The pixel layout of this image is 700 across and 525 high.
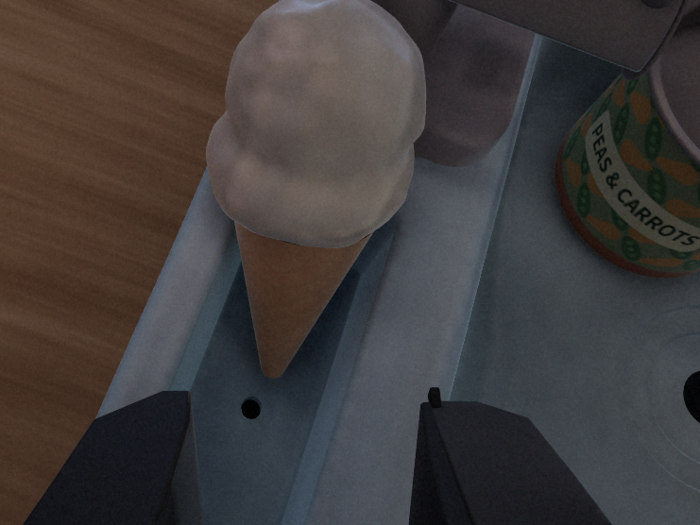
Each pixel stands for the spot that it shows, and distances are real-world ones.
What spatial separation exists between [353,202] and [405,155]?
0.58 inches

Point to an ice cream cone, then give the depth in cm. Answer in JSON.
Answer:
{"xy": [341, 89], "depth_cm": 12.8}

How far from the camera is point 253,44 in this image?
0.440 ft

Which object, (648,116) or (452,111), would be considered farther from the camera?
(648,116)

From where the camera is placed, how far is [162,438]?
8.2 centimetres

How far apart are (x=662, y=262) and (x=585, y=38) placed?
10.7 centimetres

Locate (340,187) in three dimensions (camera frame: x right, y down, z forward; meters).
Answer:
(-0.002, -0.014, 0.138)

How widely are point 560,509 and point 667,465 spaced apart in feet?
0.575

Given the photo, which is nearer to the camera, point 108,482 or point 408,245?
point 108,482

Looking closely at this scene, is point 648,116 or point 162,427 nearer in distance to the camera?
point 162,427

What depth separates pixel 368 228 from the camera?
14.7cm

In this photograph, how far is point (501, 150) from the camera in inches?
7.45

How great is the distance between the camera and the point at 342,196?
0.139 metres

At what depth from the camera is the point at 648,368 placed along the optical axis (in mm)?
239

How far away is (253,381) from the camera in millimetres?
194

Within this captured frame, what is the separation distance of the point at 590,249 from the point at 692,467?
7.2cm

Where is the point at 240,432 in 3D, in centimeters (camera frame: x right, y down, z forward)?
(-2.7, 4.3, 18.8)

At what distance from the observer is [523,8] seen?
15.0 centimetres
